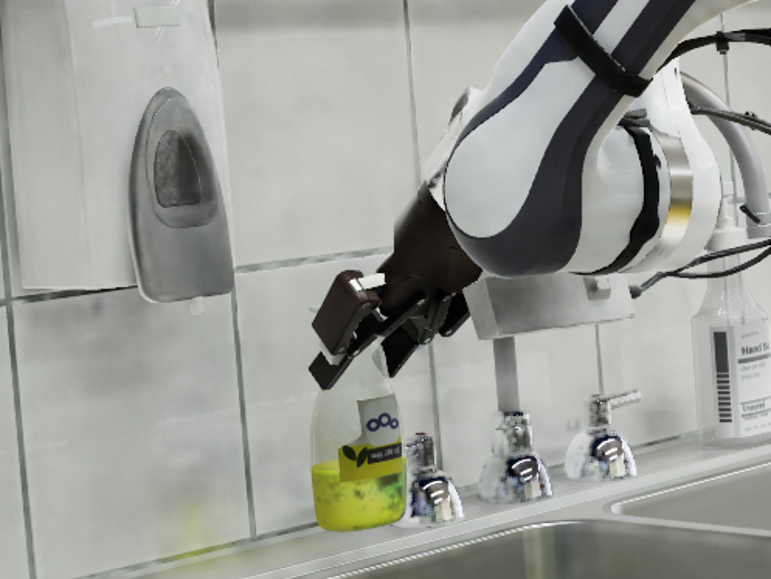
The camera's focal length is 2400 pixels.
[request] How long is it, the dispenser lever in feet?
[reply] Best guess, 0.5 ft.
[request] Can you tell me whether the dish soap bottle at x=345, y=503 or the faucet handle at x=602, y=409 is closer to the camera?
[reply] The dish soap bottle is nearer.
